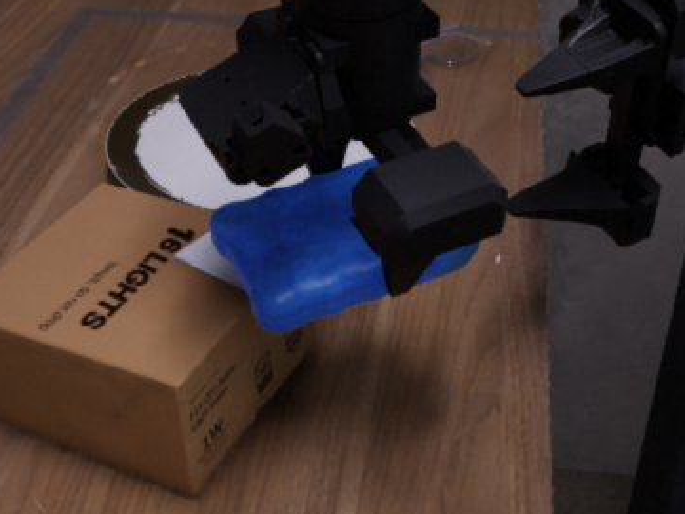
Between the spot at (501,126) and the spot at (77,429), what's closest to the camera?
=> The nearer one is the spot at (77,429).
Please report the distance between the lens and the spot at (320,233).
=> It's about 22.5 in away.
which is deeper the spot at (284,259) or the spot at (103,267)
=> The spot at (103,267), by depth.
Where along the depth axis is the brown cardboard box at (124,381), counting from the camera?
=> I'd estimate 22.8 in.
If I'm looking through this camera, how far away is the spot at (278,195)?
=> I'd estimate 23.3 in.
Is the spot at (128,396) more distant from the camera than 48 in? (yes/no)
=> No
